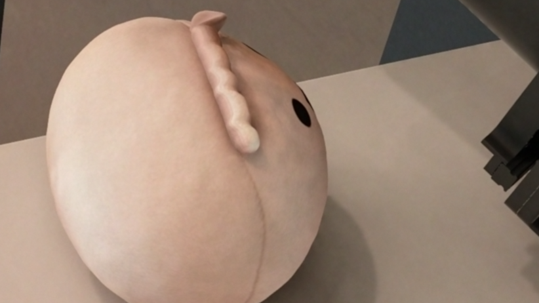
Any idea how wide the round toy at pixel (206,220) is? 8.9 centimeters
